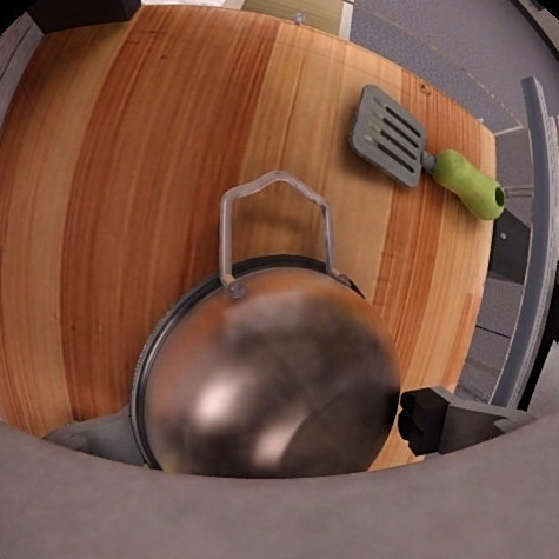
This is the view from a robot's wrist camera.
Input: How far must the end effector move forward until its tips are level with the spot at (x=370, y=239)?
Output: 1.9 centimeters
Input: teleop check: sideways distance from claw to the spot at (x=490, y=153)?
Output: 12.0 centimeters right
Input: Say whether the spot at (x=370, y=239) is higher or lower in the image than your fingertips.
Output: higher
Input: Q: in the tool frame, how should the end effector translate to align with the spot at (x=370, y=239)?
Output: 3.2 centimeters right and 6.2 centimeters up
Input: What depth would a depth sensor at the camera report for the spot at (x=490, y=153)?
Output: 11.1 centimeters
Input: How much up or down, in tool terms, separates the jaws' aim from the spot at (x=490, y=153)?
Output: 12.5 centimeters up
